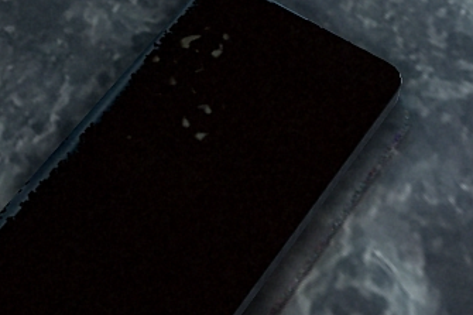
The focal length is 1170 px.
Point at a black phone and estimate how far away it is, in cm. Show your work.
Location: (216, 108)
Endpoints: (80, 122), (276, 266)
Apparent size = sqrt((276 - 80)**2 + (266 - 122)**2) = 243 px
Actual size ~ 8.8 cm
Distance = focal length * actual size / apparent size = 1170 * 8.8 / 243 = 42.4 cm
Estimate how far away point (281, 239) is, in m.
0.392
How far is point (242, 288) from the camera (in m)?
0.383
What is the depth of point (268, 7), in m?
0.443
